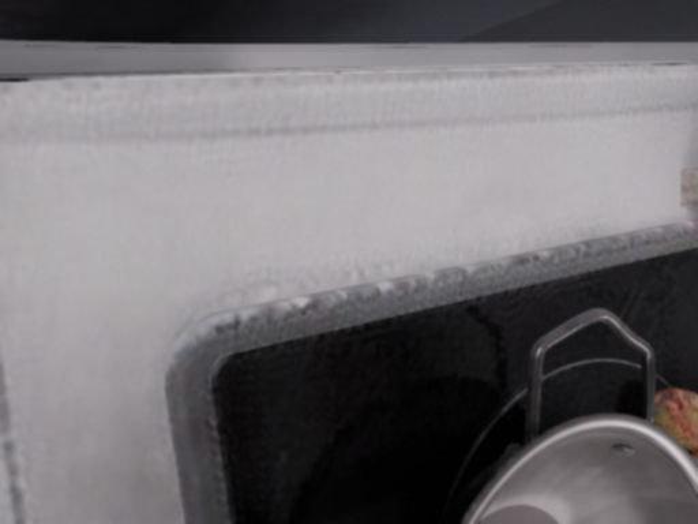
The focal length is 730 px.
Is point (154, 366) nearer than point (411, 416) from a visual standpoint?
Yes

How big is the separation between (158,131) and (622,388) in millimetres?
139

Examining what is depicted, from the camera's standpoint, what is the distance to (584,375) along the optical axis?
0.634ft

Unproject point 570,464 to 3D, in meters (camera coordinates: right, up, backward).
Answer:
(0.055, -0.050, -0.181)

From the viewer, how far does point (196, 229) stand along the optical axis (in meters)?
0.14

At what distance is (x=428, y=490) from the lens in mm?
169

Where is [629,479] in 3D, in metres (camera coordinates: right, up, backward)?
(0.070, -0.054, -0.183)

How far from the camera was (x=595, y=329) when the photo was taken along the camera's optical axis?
0.20 meters

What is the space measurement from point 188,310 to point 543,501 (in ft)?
0.34

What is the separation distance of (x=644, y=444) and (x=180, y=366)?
0.10 metres

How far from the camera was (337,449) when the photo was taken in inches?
6.18

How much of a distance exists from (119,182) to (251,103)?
0.03 meters

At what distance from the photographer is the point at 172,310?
14.3cm

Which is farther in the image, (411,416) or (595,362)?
(595,362)

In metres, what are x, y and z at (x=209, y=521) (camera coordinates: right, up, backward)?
(-0.027, -0.050, -0.143)

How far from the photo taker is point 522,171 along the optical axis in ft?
0.61

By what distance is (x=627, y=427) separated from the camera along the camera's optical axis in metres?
0.16

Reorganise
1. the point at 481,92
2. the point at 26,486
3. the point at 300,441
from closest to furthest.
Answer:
1. the point at 26,486
2. the point at 300,441
3. the point at 481,92

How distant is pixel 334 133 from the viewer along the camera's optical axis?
0.16 metres

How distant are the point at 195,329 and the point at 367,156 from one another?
0.05m

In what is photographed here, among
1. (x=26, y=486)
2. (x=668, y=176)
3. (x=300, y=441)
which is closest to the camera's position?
(x=26, y=486)

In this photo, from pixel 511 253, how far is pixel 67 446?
0.367ft
